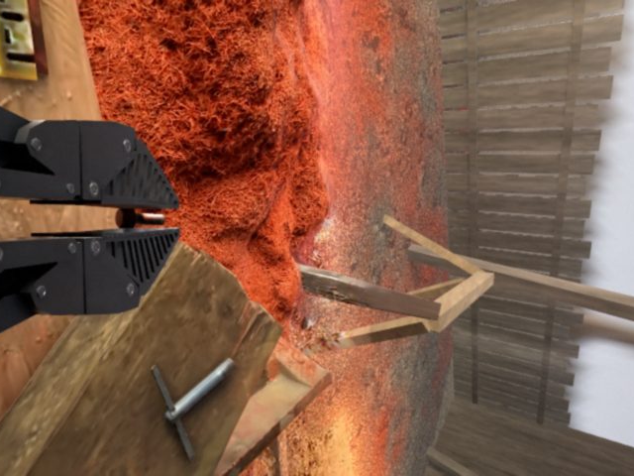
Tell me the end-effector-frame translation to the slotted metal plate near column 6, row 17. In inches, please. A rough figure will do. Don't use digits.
Five inches left; five inches up; three inches forward
